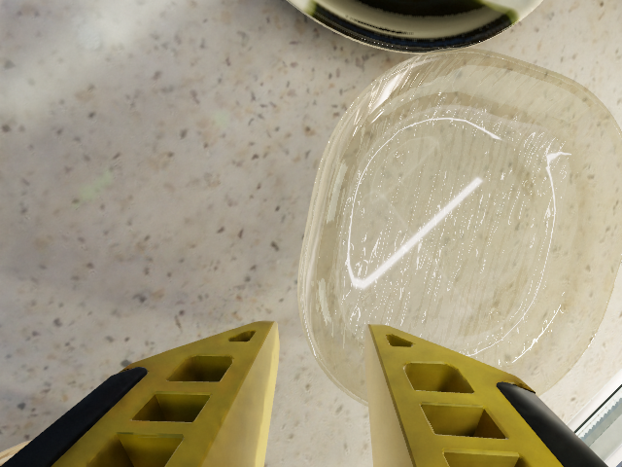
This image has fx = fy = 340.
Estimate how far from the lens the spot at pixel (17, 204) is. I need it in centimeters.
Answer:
11.4 cm
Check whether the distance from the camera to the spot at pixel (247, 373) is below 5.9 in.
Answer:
Yep
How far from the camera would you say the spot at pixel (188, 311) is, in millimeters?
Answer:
132 mm
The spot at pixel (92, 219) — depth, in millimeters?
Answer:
120 mm
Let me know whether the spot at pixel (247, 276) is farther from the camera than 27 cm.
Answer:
Nope
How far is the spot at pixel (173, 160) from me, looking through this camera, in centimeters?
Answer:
12.2 cm
